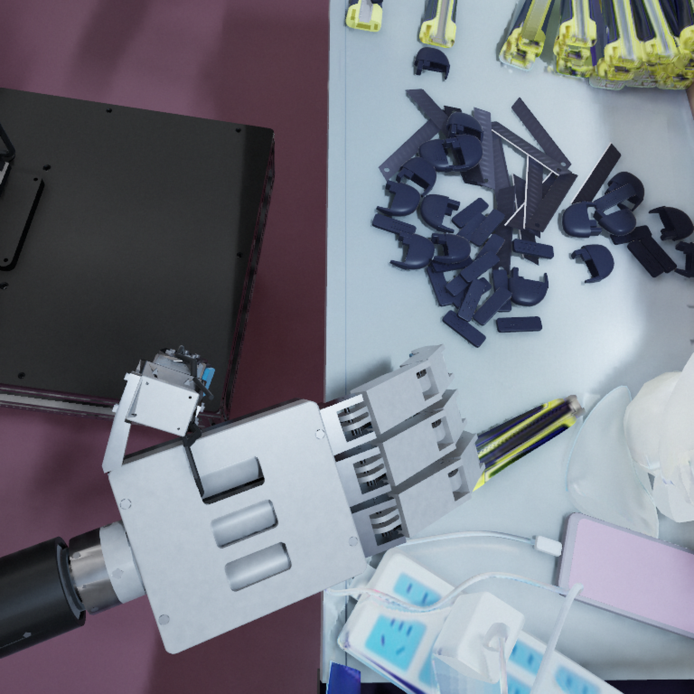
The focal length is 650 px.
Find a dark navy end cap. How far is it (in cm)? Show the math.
Location: (533, 295)
Endpoints: (507, 284), (546, 292)
Size in the image = √((546 - 507)² + (292 - 284)²) = 40 px
Real size ≈ 3.6 cm
Depth = focal length × real size / size in the image = 650 × 3.6 / 40 = 58.5 cm
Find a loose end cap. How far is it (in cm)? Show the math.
Location: (597, 255)
Endpoints: (585, 244), (603, 279)
Size in the image = √((603 - 585)² + (279 - 244)²) = 39 px
Real size ≈ 3.8 cm
Depth = focal length × real size / size in the image = 650 × 3.8 / 39 = 63.3 cm
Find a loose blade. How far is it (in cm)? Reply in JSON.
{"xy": [561, 183], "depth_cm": 64.7}
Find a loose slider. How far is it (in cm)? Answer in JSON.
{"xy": [386, 222], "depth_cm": 61.1}
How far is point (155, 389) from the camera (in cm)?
32.2
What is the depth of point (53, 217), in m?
1.014
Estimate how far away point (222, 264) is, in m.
1.009
